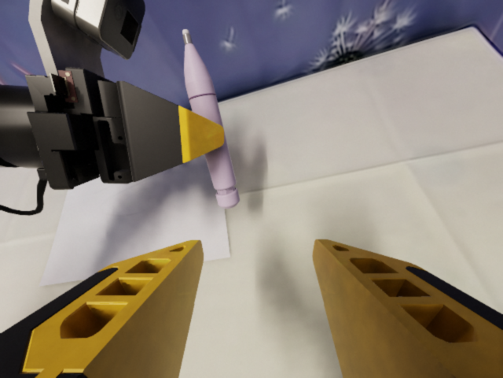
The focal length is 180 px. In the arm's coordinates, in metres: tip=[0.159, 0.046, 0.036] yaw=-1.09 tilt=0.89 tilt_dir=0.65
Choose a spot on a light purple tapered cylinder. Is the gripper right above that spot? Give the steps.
Light purple tapered cylinder: at (203, 81)
Going straight down, the gripper lands at: (279, 256)
Offset right in the picture ≈ -0.035 m
Offset up in the picture ≈ 0.117 m
Picture right, in the arm's axes = (cos(yaw), sin(yaw)) = (cos(-1.09), sin(-1.09)) = (0.462, -0.887)
Picture up, in the arm's axes = (-sin(yaw), cos(yaw)) = (0.887, 0.462)
Move = offset right · picture right + offset up · picture up = -0.035 · (0.462, -0.887) + 0.117 · (0.887, 0.462) = (0.088, 0.085) m
New position = tip + move = (0.159, 0.046) + (0.088, 0.085) = (0.247, 0.131) m
Distance to move = √(0.088² + 0.085²) = 0.122 m
Lined up (within 0.02 m)? 0.122 ≥ 0.02, so no
